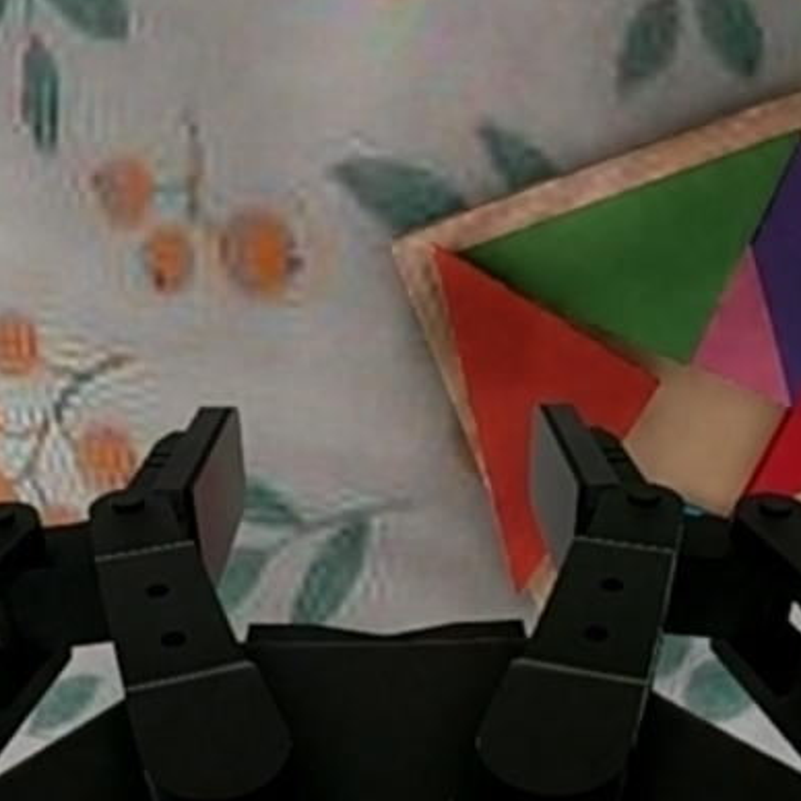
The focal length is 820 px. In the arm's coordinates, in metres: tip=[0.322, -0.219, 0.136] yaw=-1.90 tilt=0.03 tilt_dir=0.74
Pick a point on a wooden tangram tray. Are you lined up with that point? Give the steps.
Wooden tangram tray: pixel (500, 215)
Where the gripper would land: (394, 358)
Error right in the image ≈ 0.026 m
Error up in the image ≈ 0.039 m
Image right, in the arm's axes = (cos(yaw), sin(yaw)) = (cos(-1.90), sin(-1.90)) = (-0.323, -0.946)
Image up, in the arm's axes = (-sin(yaw), cos(yaw)) = (0.946, -0.323)
Move = error right × image right + error up × image up = 0.026 × (-0.323, -0.946) + 0.039 × (0.946, -0.323) = (0.028, -0.037) m
Target = tip + move = (0.322, -0.219) + (0.028, -0.037) = (0.350, -0.256) m
Distance to move = √(0.028² + (-0.037)²) = 0.046 m
Lined up (within 0.02 m)? 0.046 ≥ 0.02, so no
